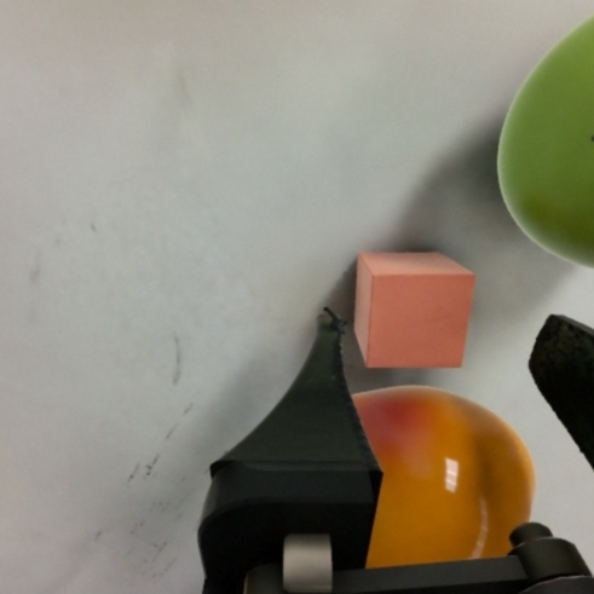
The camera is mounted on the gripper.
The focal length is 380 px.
- Is the light red cube at 402,289 out past 5.5 centimeters from the camera? Yes or no?
- yes
- Is point 306,426 out past 8.2 centimeters from the camera? Yes or no?
- no
- Is point 211,330 out past 10 centimeters from the camera? Yes or no?
- yes
- Is point 571,0 out past 8 centimeters from the camera? Yes or no?
- yes
- Is point 436,474 out past 20 centimeters from the camera? Yes or no?
- no
